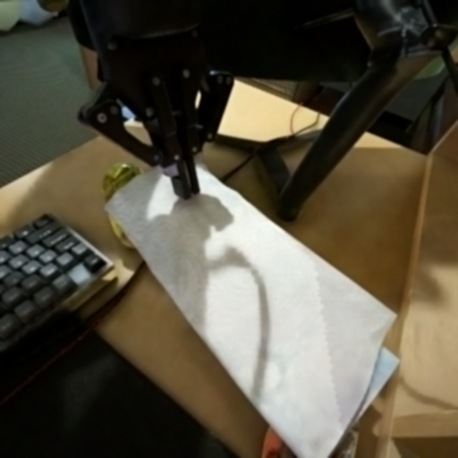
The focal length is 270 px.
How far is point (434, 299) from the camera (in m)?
0.357
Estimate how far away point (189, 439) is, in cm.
24.4
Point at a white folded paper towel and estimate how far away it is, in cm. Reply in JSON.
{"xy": [297, 326], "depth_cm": 23.1}
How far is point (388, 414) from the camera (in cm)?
27.1
